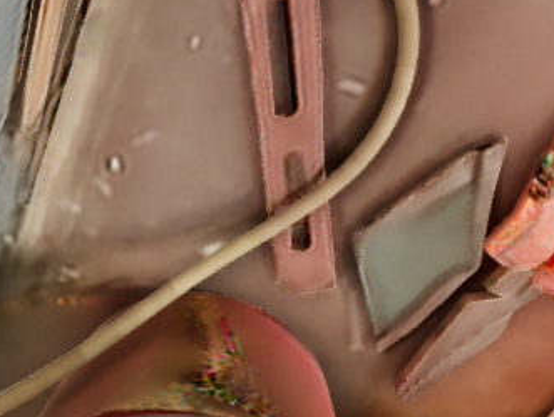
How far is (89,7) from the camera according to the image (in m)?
0.198

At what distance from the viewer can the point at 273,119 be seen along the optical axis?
212 millimetres

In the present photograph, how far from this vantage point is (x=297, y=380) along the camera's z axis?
0.207m

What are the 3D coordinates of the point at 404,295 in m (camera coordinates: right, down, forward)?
(0.051, 0.036, 0.238)

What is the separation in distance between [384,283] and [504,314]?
4.8 centimetres

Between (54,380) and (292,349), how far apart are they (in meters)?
0.093

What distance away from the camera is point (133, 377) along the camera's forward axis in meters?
0.179

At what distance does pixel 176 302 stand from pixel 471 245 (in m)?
0.118

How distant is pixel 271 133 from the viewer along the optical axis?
214mm

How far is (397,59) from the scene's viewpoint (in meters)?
0.204

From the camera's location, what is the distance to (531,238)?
0.219 metres

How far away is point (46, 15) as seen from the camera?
0.631 ft

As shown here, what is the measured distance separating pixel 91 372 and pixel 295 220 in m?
0.094

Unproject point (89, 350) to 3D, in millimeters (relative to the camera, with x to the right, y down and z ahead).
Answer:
(-65, 49, 188)

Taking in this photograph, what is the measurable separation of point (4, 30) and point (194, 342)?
12.6 centimetres

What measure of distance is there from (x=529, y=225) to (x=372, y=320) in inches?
2.76

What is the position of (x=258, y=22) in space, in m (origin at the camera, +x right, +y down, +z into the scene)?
(-0.007, -0.063, 0.199)

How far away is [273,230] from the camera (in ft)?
0.722
